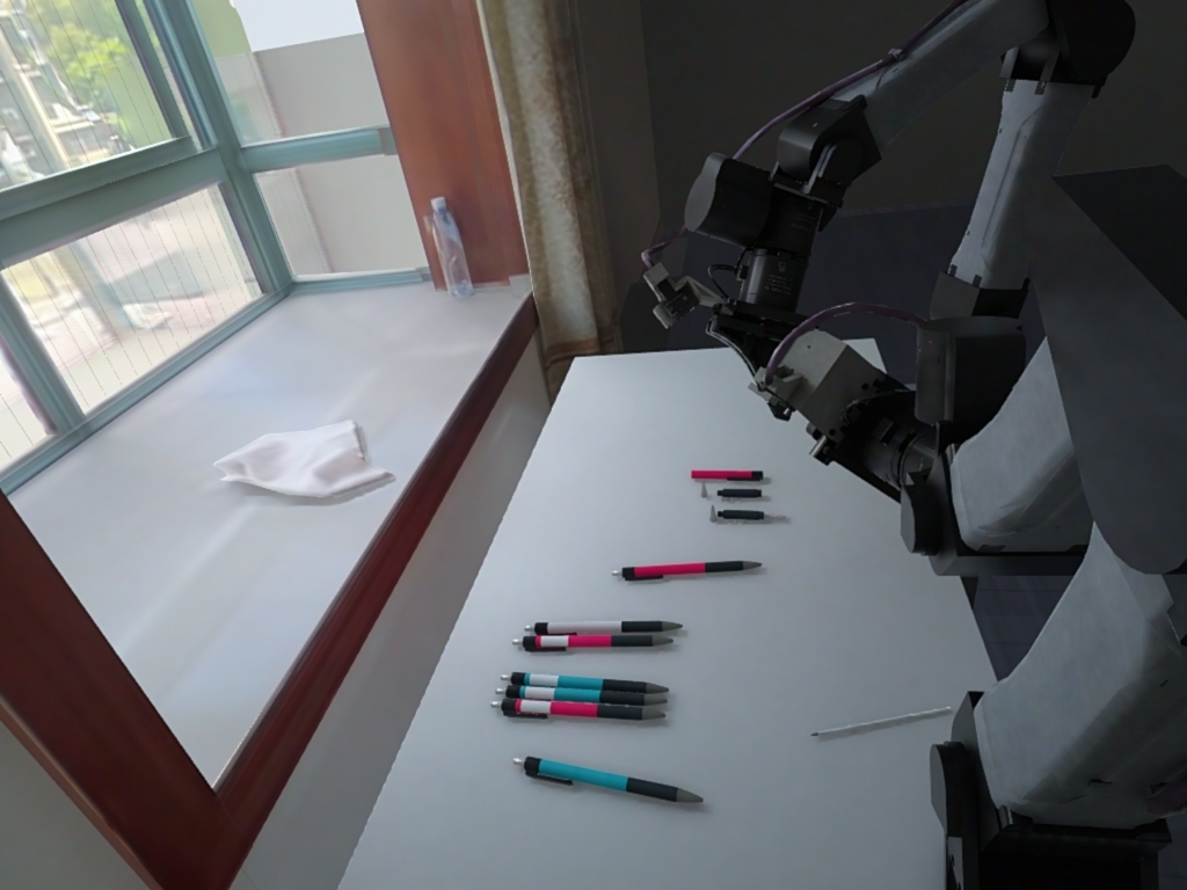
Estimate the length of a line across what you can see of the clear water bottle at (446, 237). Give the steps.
Physical span ≈ 23.6 cm
Edge pixels: (437, 198), (461, 296)
Span in pixels = √((461 − 437)² + (296 − 198)²) = 101 px
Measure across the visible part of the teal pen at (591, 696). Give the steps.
Physical span ≈ 14.2 cm
Edge pixels: (495, 691), (667, 701)
Span in pixels = √((667 − 495)² + (701 − 691)²) = 172 px
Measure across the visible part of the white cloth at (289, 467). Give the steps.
Physical span ≈ 22.1 cm
Edge pixels: (221, 479), (365, 455)
Span in pixels = √((365 − 221)² + (479 − 455)²) = 146 px
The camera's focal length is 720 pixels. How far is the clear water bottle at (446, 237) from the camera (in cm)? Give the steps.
Distance = focal length × physical span / span in pixels = 720 × 23.6 / 101 = 168.2 cm
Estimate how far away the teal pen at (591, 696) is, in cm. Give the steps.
Distance = focal length × physical span / span in pixels = 720 × 14.2 / 172 = 59.4 cm
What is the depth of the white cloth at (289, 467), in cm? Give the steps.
Distance = focal length × physical span / span in pixels = 720 × 22.1 / 146 = 109.0 cm
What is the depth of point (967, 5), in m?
0.640
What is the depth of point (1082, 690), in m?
0.245
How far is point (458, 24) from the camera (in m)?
1.418
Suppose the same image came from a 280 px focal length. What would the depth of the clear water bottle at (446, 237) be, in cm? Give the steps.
Distance = focal length × physical span / span in pixels = 280 × 23.6 / 101 = 65.4 cm
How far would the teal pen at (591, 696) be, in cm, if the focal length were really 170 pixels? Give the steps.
Distance = focal length × physical span / span in pixels = 170 × 14.2 / 172 = 14.0 cm
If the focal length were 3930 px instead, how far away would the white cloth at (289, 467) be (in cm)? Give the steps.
Distance = focal length × physical span / span in pixels = 3930 × 22.1 / 146 = 594.9 cm
